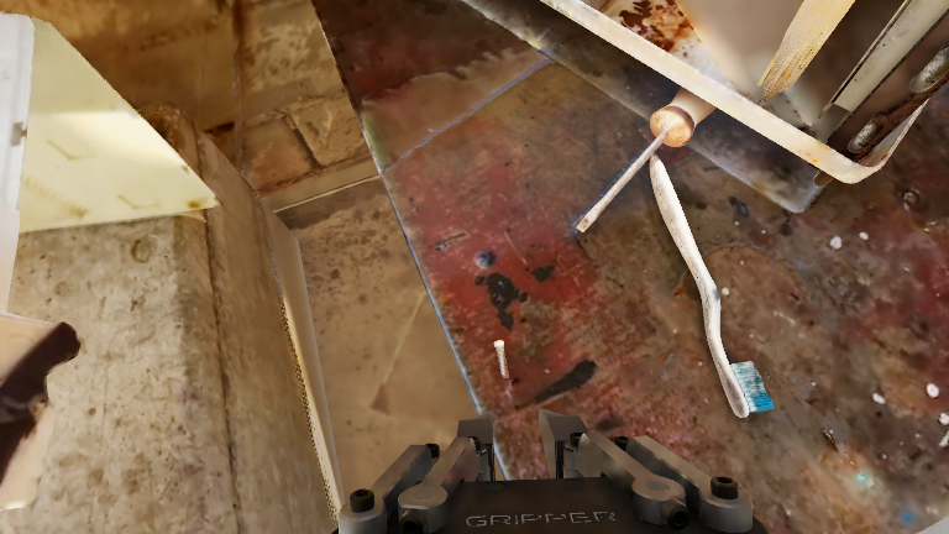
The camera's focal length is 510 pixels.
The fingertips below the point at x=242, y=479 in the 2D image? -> No.
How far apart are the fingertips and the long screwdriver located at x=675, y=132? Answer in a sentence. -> The long screwdriver located at x=675, y=132 is 23.9 centimeters away.
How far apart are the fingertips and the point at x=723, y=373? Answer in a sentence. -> The point at x=723, y=373 is 15.9 centimeters away.
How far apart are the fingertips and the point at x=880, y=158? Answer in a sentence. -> The point at x=880, y=158 is 26.9 centimeters away.
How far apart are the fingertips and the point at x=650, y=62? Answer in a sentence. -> The point at x=650, y=62 is 25.4 centimeters away.
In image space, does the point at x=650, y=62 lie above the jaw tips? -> Yes.
